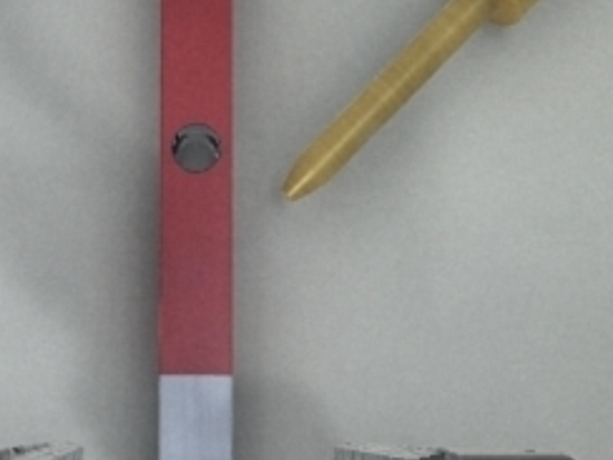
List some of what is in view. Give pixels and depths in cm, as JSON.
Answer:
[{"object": "red bar", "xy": [199, 104], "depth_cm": 10.8}]

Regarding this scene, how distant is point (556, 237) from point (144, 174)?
0.162ft

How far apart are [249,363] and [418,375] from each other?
0.065 feet

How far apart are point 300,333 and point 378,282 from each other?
1.1 centimetres

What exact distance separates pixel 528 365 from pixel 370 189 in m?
0.028

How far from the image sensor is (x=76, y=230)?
0.371 ft

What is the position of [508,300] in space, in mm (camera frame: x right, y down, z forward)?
(24, 8, 118)

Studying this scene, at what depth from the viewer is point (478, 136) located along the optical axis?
12.1 cm

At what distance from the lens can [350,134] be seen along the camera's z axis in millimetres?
111

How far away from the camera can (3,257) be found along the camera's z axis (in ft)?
0.366

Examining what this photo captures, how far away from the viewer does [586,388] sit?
0.118m

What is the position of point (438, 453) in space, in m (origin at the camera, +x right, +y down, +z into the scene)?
(0.008, 0.013, 0.058)

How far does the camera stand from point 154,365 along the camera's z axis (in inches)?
4.41

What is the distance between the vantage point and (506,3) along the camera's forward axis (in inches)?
4.53

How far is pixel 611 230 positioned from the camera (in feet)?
0.397
